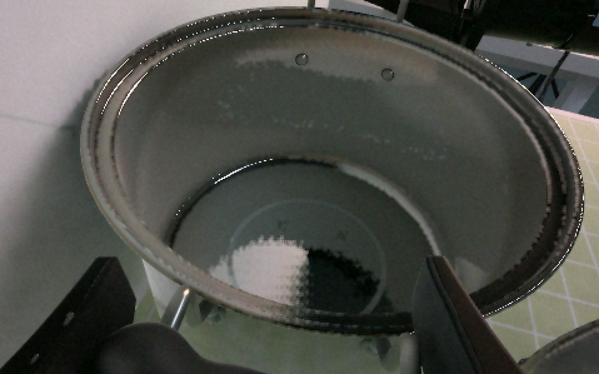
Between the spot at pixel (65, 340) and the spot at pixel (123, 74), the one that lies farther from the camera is the spot at pixel (123, 74).
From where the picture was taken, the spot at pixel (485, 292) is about 148 millimeters away.
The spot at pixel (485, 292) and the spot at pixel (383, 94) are 186 millimeters apart.
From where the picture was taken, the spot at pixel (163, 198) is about 280 millimeters away.
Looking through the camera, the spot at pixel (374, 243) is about 308 millimeters away.
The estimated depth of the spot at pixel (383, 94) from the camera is 303 millimeters.
